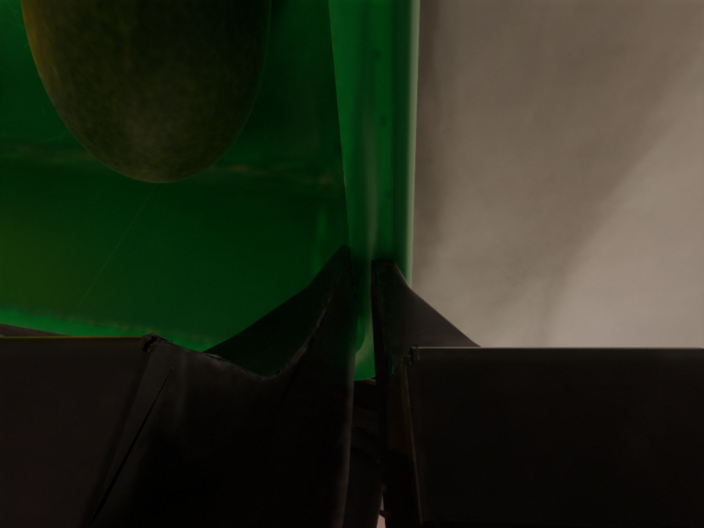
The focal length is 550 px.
Where along the depth axis is the spot at (170, 304), counting from the camera? Round it. Tell me briefly. Answer: It's 7 inches away.
Please report the distance between the lens and the spot at (277, 8). Round it. Tell me briefly. Answer: Roughly 6 inches.
How far apart, point to point, are the spot at (75, 224) and the spot at (277, 8)? Round it. Tell me briefly. Answer: About 4 inches.
Is the spot at (189, 258) less than 15 inches out from the lens? Return a boolean. Answer: True
distance from camera to the spot at (75, 224)? Round it. Tell me briefly. Answer: About 8 inches from the camera.
